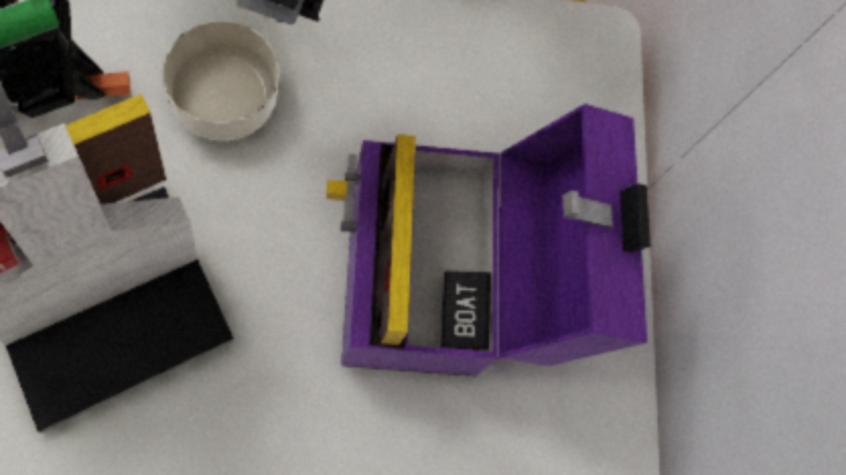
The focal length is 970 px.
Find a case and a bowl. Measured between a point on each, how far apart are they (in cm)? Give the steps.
Case: pixel (552, 256), depth ≈ 85.6 cm
Bowl: pixel (220, 55), depth ≈ 99.2 cm
Difference across the image ≈ 36.6 cm
Depth difference = 99.2 - 85.6 = 13.6 cm
Distance = √(difference across the image² + depth difference²) = √(36.6² + 13.6²) = 39.0 cm
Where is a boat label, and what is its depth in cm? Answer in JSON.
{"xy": [467, 309], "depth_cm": 83.8}
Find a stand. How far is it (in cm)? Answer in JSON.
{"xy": [72, 327], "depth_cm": 85.8}
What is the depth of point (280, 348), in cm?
88.6
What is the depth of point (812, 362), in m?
0.655
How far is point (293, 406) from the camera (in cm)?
86.7
